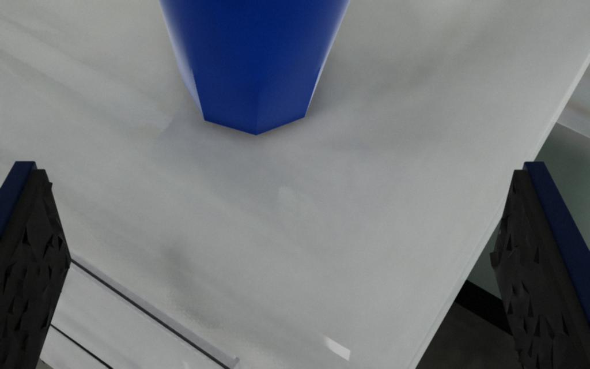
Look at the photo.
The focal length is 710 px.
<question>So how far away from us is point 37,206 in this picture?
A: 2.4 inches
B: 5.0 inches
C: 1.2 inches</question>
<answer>B: 5.0 inches</answer>
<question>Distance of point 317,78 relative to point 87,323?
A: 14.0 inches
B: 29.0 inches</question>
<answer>A: 14.0 inches</answer>
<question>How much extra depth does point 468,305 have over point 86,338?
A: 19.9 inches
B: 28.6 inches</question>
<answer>A: 19.9 inches</answer>
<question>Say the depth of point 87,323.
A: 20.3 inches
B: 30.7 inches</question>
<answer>A: 20.3 inches</answer>
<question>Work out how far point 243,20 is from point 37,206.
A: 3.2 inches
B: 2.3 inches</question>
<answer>A: 3.2 inches</answer>
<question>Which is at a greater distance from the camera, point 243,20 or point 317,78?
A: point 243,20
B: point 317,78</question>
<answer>B: point 317,78</answer>
